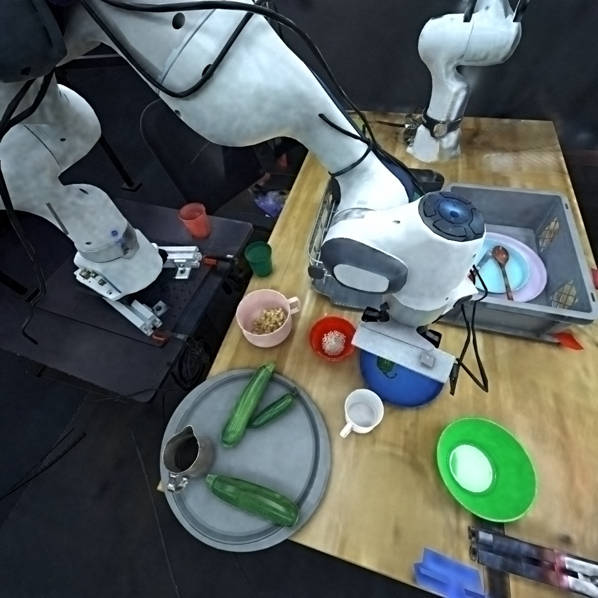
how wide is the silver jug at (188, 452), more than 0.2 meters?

no

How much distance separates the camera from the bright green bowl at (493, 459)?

0.563 meters

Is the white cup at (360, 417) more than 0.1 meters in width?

no

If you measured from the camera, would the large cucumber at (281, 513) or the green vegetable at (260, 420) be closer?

the large cucumber

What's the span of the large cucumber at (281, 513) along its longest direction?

0.186 meters

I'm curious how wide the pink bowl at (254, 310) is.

0.138 meters

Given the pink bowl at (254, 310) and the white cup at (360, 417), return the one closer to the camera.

the white cup

